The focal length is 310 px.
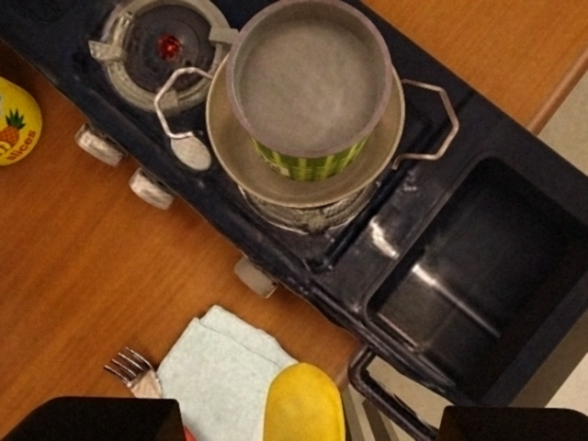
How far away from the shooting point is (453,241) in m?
0.202

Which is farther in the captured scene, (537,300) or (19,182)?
(19,182)

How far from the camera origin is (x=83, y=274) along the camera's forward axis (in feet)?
0.743

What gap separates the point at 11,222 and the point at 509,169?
341 millimetres

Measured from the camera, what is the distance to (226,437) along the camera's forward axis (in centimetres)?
20.9

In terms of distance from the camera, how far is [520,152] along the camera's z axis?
0.176 meters

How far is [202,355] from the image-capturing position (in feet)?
0.705

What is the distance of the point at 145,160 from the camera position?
0.183m

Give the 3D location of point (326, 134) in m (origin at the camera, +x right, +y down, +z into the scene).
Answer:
(0.013, -0.035, 0.126)

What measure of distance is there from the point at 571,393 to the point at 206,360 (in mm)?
248

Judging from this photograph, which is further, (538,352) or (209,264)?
(209,264)

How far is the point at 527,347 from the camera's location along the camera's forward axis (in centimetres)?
16.8

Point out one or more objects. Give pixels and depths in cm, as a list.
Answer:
- red-handled fork (141, 386): 21.6 cm
- grey pot (238, 163): 17.2 cm

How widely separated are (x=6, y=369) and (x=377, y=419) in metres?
0.812

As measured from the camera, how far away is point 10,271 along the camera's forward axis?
22.8 cm

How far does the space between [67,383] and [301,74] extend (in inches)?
10.19

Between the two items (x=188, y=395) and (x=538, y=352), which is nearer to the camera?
(x=538, y=352)

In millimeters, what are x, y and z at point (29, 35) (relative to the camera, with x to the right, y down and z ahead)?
(-159, -112, 188)
